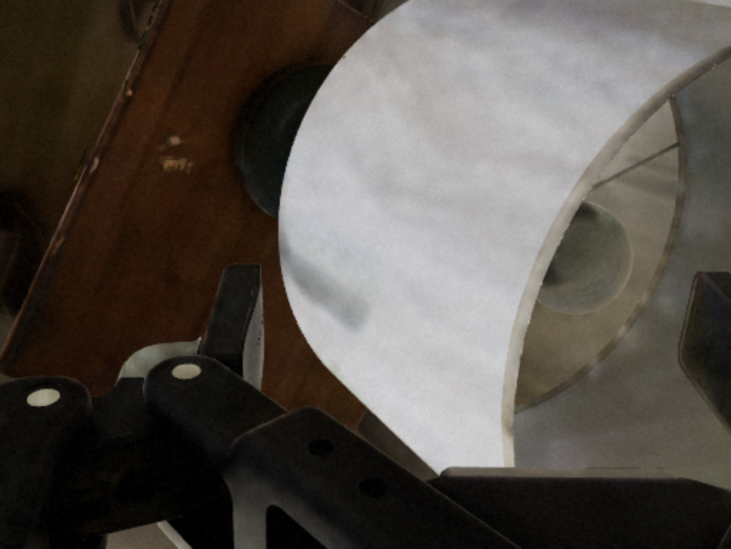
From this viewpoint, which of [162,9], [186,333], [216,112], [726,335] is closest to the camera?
[726,335]

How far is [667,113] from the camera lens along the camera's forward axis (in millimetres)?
768

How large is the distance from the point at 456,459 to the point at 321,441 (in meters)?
0.243

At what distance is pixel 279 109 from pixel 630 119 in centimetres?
46.3

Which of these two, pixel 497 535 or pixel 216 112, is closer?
pixel 497 535

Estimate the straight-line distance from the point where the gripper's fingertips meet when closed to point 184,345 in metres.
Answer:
0.068

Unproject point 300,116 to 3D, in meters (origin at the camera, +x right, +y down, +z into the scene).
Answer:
(-0.056, -0.136, 0.697)

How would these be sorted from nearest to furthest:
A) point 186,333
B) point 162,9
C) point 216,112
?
point 162,9
point 216,112
point 186,333

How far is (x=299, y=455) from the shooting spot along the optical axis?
91mm

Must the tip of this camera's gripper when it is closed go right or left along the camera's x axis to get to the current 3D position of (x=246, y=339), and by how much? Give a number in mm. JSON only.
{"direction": "left", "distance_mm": 40}

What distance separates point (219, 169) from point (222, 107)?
0.054 meters

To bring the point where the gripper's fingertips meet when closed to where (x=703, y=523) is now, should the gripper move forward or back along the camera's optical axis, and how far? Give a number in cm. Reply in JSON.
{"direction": "back", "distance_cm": 8.1}

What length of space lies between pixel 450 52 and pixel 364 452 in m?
0.302

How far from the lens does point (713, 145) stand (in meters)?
0.504

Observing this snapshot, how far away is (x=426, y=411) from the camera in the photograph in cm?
33.5

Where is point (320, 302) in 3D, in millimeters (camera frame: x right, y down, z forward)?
(-23, 14, 417)

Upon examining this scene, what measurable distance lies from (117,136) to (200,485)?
59.7 centimetres

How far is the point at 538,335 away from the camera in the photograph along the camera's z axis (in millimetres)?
852

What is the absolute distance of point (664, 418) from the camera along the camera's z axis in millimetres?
492

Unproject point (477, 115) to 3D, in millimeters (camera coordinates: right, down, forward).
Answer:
(45, -63, 322)

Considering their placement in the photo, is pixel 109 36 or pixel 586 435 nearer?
pixel 586 435

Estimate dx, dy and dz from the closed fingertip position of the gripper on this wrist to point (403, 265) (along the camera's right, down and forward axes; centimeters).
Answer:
(-0.6, -0.6, 16.0)

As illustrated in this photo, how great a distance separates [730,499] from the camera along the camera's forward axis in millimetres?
97

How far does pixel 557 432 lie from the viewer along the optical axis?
52.2 centimetres

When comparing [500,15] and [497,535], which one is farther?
[500,15]

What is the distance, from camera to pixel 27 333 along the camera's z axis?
2.235 ft

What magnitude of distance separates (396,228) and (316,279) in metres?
0.086
